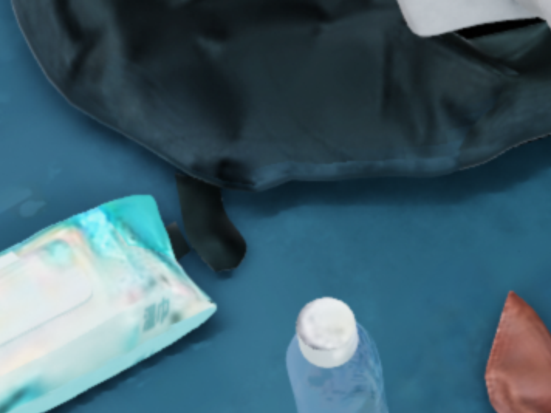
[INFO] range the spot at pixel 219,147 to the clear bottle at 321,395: 0.25 m
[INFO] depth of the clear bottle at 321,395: 1.27 m
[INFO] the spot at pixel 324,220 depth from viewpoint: 1.48 m
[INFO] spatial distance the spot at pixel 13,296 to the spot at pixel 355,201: 0.22 m
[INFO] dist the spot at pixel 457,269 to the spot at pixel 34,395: 0.26 m
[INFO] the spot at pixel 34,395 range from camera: 1.41 m
